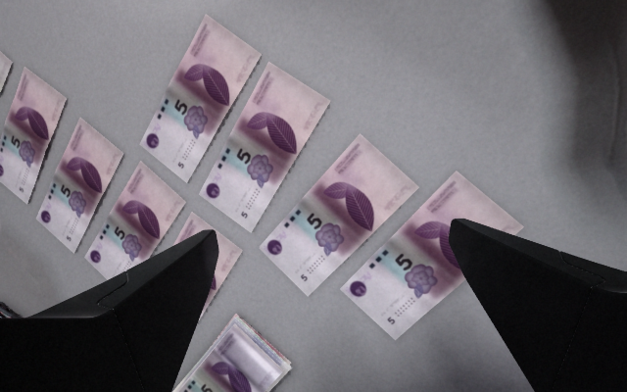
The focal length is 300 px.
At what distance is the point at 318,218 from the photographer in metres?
0.257

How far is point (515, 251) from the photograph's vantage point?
0.262 feet

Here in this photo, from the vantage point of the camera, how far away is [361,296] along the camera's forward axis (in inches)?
10.16

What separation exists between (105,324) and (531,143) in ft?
0.840

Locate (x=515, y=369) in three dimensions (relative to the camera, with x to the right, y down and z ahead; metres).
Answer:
(0.159, 0.137, 0.237)

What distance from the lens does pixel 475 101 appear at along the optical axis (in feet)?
0.705

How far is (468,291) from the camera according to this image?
0.238 m

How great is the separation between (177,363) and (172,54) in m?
0.275

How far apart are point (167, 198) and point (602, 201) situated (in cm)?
35.4

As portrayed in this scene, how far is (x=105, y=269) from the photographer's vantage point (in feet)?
1.070

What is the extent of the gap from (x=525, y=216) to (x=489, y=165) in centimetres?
4.6

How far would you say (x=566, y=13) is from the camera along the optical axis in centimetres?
18.6

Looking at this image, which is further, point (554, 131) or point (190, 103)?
point (190, 103)

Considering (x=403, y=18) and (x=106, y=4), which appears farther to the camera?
(x=106, y=4)

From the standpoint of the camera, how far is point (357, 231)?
250 millimetres

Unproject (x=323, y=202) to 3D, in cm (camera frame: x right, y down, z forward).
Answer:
(0.9, 0.5, 25.4)

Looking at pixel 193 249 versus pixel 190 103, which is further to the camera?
pixel 190 103

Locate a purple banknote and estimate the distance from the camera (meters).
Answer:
(391, 275), 0.249 meters
